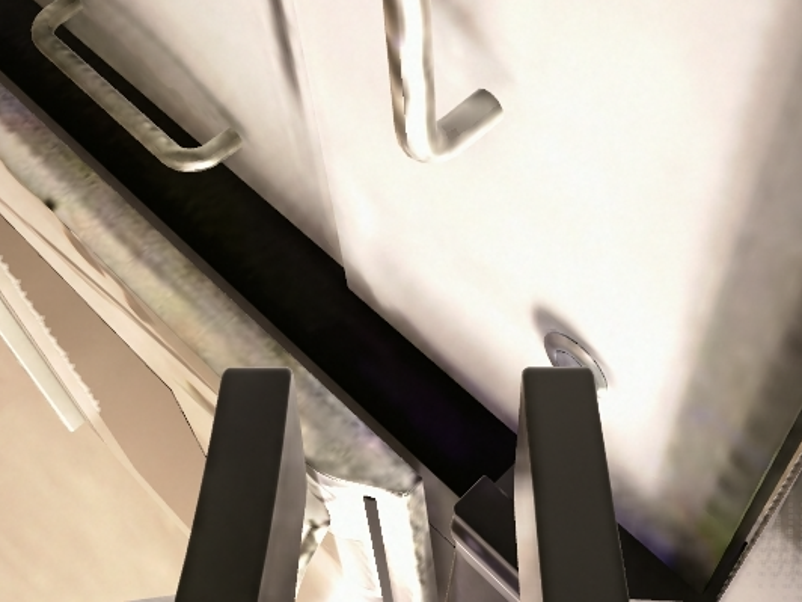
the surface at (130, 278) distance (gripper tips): 32.0 centimeters
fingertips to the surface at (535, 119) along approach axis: 12.1 centimeters
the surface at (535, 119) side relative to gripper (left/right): right
